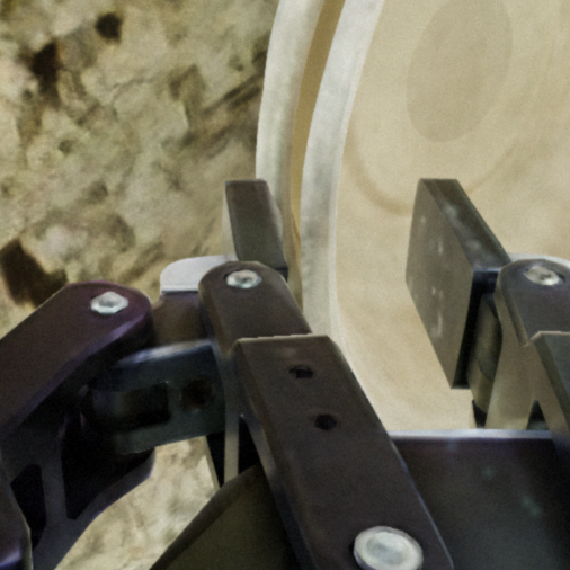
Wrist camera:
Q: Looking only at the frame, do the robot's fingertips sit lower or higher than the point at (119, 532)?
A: higher
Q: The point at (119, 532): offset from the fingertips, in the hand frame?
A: 4.8 cm to the left, 14.5 cm down, 7.6 cm forward
